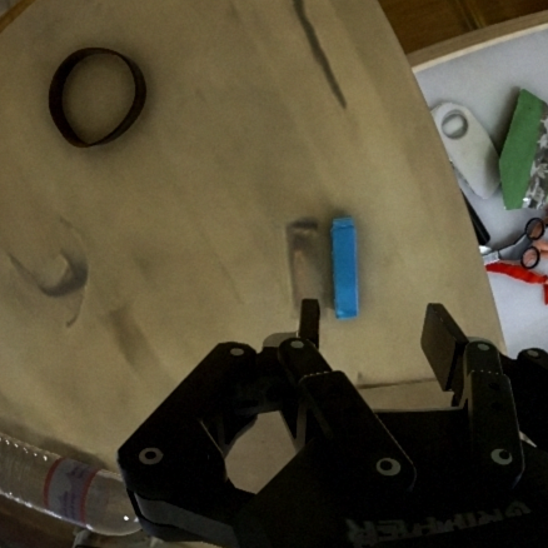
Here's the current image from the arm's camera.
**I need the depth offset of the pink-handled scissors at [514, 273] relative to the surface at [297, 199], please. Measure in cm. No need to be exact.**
18

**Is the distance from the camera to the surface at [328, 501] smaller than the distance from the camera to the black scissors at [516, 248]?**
Yes

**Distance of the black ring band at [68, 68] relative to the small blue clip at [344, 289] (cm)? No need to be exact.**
20

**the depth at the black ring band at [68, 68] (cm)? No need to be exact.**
18

